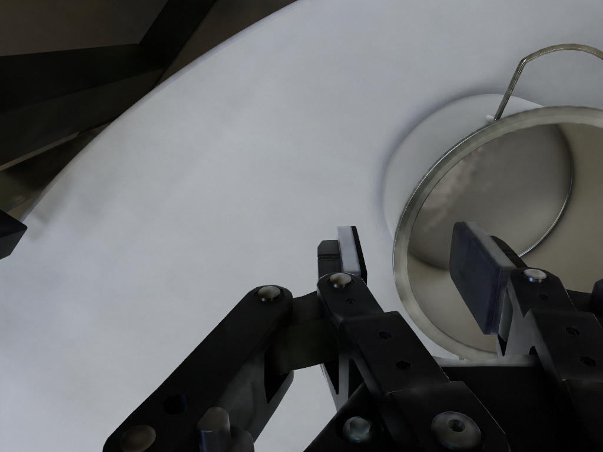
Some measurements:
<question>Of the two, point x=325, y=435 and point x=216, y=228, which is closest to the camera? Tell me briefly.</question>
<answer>It's point x=325, y=435.</answer>
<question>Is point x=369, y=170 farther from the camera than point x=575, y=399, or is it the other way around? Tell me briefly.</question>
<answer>point x=369, y=170</answer>
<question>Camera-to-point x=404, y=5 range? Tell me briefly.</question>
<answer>Point x=404, y=5 sits about 7.6 in away.</answer>
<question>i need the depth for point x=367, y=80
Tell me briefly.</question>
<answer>Roughly 8.1 in from the viewpoint.</answer>
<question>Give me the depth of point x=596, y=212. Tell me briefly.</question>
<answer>Approximately 7.9 in.</answer>
